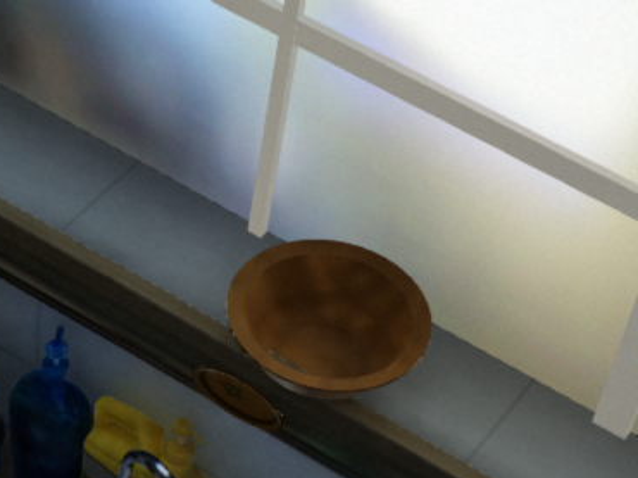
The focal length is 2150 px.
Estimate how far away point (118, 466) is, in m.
2.726
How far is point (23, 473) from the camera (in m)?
2.847
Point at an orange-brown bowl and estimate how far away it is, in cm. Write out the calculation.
Pixel: (362, 301)
Edge pixels: (227, 319), (430, 319)
Span in pixels = 430 - 227 = 203 px
Real span ≈ 24.2 cm
Depth = focal length · real span / span in pixels = 2150 · 24.2 / 203 = 256.3 cm
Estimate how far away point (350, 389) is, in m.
2.459
